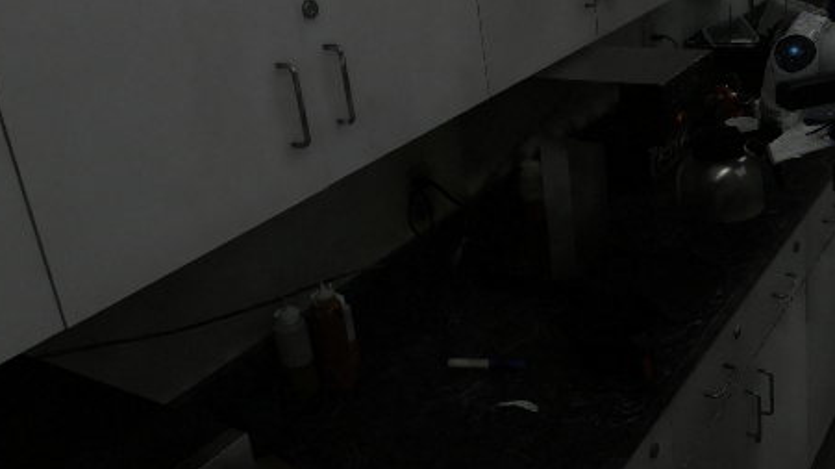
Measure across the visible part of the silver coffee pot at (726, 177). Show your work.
Actual size ≈ 15.8 cm
Opposite edges: (678, 180), (760, 174)
Size in the image = √((760 - 678)² + (180 - 174)²) = 82 px
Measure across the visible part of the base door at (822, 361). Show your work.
Actual size ≈ 58.4 cm
Opposite edges: (815, 455), (834, 232)
Size in the image = √((834 - 815)² + (455 - 232)²) = 224 px
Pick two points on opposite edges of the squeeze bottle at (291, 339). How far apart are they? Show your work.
Actual size ≈ 18.6 cm
Opposite edges: (282, 296), (305, 400)
Size in the image = √((305 - 282)² + (400 - 296)²) = 107 px
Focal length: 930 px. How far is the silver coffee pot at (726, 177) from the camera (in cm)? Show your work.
Distance = focal length · actual size / size in the image = 930 · 15.8 / 82 = 179.2 cm
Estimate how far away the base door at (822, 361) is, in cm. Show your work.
Distance = focal length · actual size / size in the image = 930 · 58.4 / 224 = 242.5 cm
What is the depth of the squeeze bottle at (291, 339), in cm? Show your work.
Distance = focal length · actual size / size in the image = 930 · 18.6 / 107 = 161.7 cm
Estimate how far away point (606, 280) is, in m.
1.81
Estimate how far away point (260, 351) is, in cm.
158.0
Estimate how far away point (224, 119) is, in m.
1.07
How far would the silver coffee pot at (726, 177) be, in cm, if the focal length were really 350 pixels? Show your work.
Distance = focal length · actual size / size in the image = 350 · 15.8 / 82 = 67.4 cm
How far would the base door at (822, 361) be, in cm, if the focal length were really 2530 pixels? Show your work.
Distance = focal length · actual size / size in the image = 2530 · 58.4 / 224 = 659.6 cm
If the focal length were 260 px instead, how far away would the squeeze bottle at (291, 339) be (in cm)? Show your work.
Distance = focal length · actual size / size in the image = 260 · 18.6 / 107 = 45.2 cm
